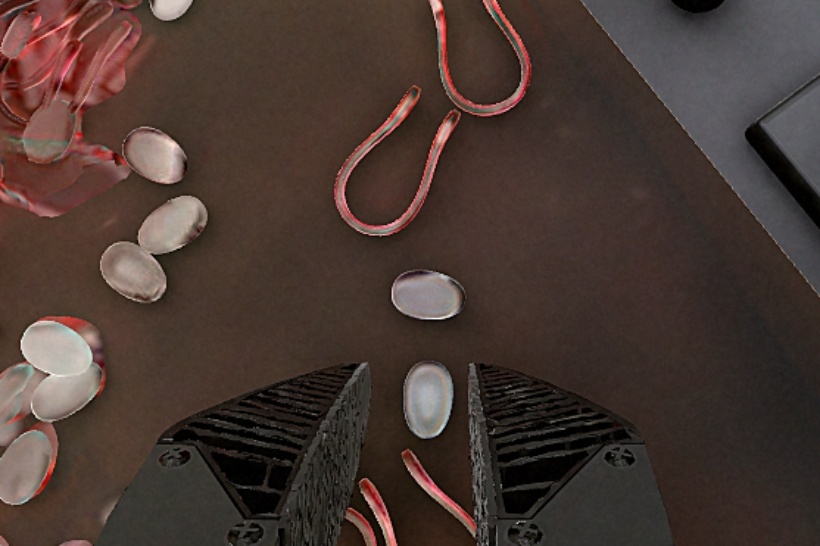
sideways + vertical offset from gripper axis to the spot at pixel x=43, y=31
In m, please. 0.094 m left / 0.074 m up.
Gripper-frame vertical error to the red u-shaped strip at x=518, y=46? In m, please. 0.071 m up.
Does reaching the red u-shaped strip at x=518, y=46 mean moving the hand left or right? Right.
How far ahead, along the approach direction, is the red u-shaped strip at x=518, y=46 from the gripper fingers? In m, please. ~0.047 m.
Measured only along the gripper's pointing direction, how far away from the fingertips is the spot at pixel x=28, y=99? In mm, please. ~43 mm.
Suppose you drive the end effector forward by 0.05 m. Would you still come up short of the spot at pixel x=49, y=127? No.
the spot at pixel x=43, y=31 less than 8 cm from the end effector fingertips No.
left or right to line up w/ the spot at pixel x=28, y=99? Left.
